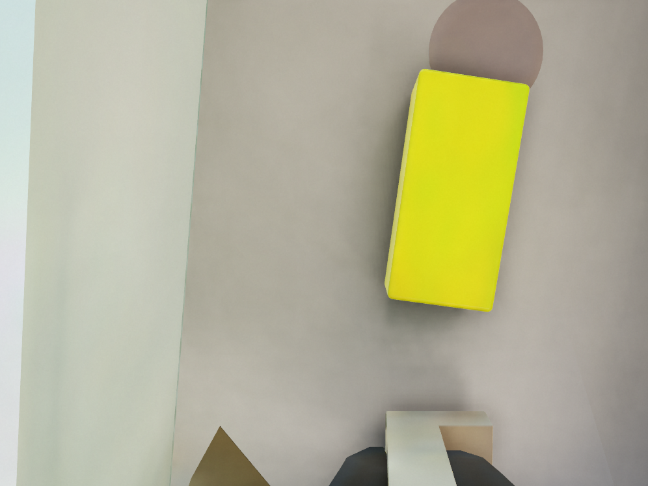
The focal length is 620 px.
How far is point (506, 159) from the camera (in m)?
0.16
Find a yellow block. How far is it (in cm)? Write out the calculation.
Location: (436, 194)
Edges: (438, 304), (472, 76)
Apparent size = √((472 − 438)² + (304 − 76)²) = 231 px
True size ≈ 5.9 cm
Distance from the camera = focal length × true size / apparent size = 620 × 5.9 / 231 = 15.8 cm
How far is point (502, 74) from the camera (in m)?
0.18
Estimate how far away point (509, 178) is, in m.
0.16
